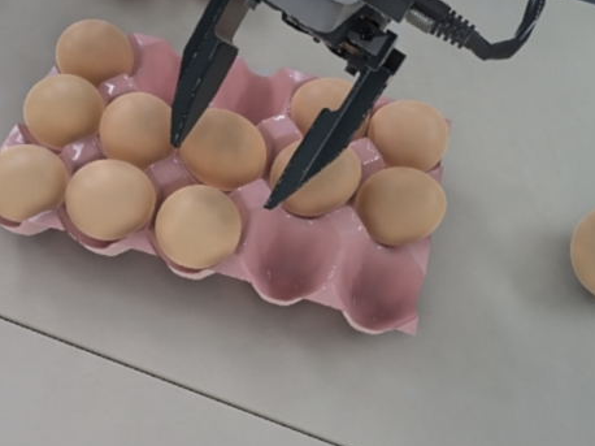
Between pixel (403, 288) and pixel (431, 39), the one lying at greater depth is pixel (431, 39).
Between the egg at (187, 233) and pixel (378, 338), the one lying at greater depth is pixel (378, 338).
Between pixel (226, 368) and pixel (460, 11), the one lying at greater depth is pixel (460, 11).
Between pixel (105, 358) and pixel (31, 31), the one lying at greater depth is pixel (31, 31).
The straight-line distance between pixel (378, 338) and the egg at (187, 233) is 12 cm.
